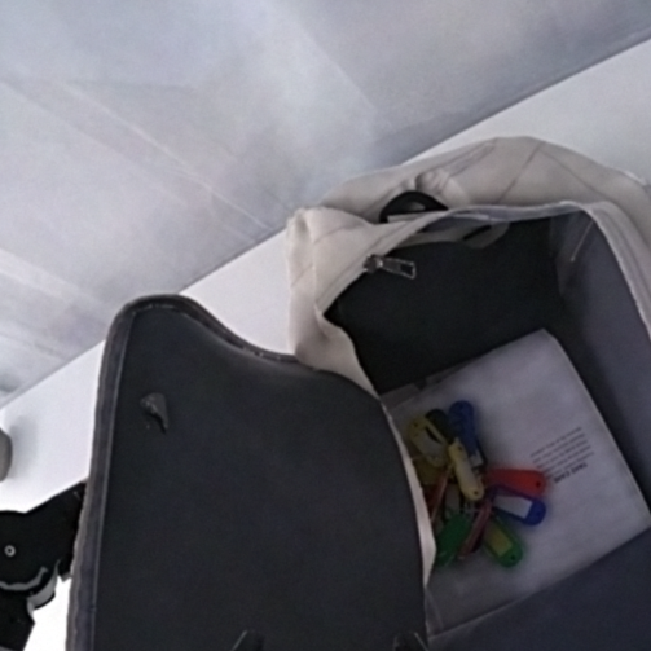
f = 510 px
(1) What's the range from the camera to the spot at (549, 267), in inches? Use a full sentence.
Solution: The spot at (549, 267) lies at roughly 13.8 inches from the camera.
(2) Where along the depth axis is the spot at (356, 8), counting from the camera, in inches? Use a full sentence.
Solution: From the lens, the spot at (356, 8) is about 16.4 inches away.
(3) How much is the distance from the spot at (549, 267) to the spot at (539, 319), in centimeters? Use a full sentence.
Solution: The actual distance between the spot at (549, 267) and the spot at (539, 319) is close to 4.0 centimeters.
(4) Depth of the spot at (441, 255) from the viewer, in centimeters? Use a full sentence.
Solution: The distance from the camera to the spot at (441, 255) is 32.7 centimeters.
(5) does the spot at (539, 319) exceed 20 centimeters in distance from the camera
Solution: Yes.
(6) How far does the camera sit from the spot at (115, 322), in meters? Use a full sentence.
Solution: The distance between the lens and the spot at (115, 322) is 0.302 meters.
